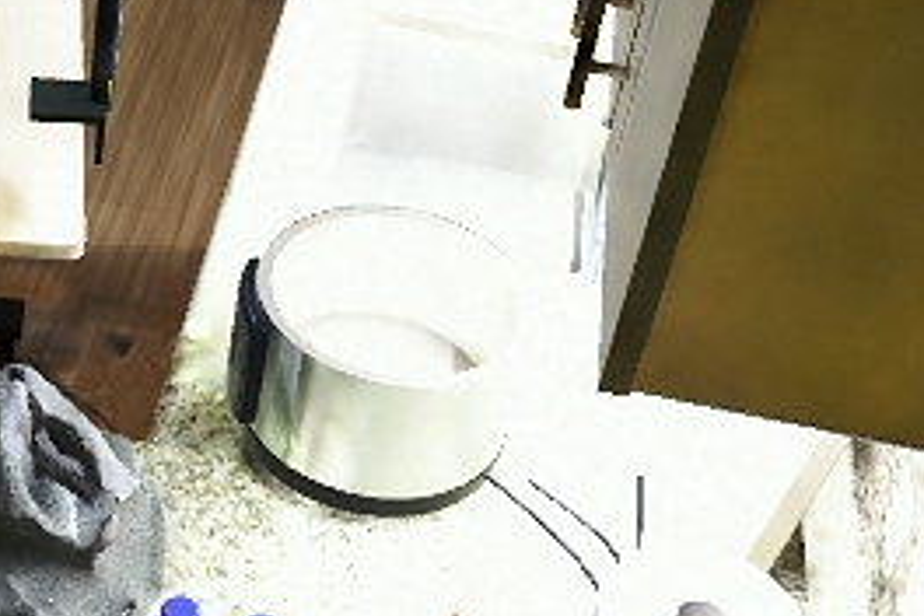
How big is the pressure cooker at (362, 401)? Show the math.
Actual size: about 29.9 cm
Opposite edges: (336, 507), (410, 210)
Size in the image = sqrt((410 - 336)^2 + (507 - 210)^2) = 306 px
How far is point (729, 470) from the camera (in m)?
1.923
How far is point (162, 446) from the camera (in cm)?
189.9
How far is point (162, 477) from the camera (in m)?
1.866
